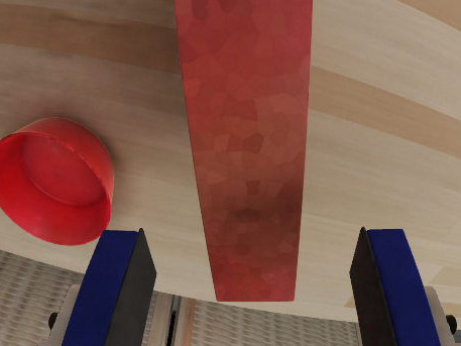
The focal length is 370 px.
(1) So is the red bowl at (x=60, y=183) left of the fingers, or right of them?
1: left
2: right
Solution: 1: left
(2) Under 40 cm from my fingertips to pixel (x=458, y=131)?
1: No
2: Yes
Solution: 2: Yes
(3) How far away from the fingertips is pixel (x=376, y=66)?
1: 12 cm
2: 7 cm
3: 4 cm
4: 21 cm
Solution: 4: 21 cm
(4) Quick one: lateral offset from the jaws to pixel (x=320, y=285)?
1: right 7 cm
2: left 7 cm
Solution: 1: right 7 cm
